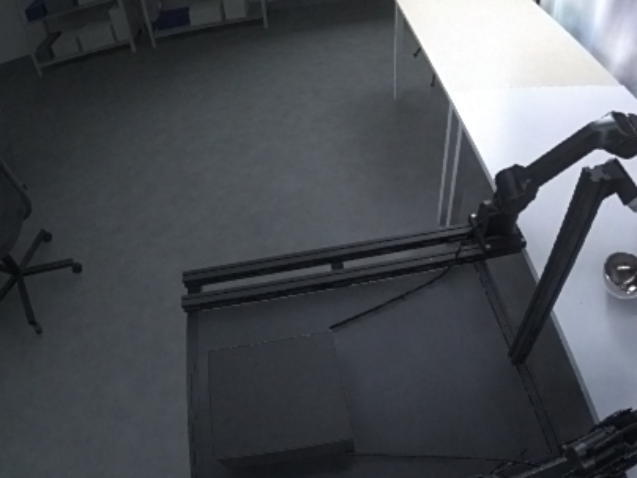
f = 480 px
Q1. What's the depth of the spot at (563, 398) in this frame?
A1. 152cm.

Q2. does the camera sit more than 50cm from the steel bowl near (615, 272)
Yes or no?
A2. Yes.

Q3. From the steel bowl near (615, 272), how far is the spot at (562, 40)?
A3. 134cm.

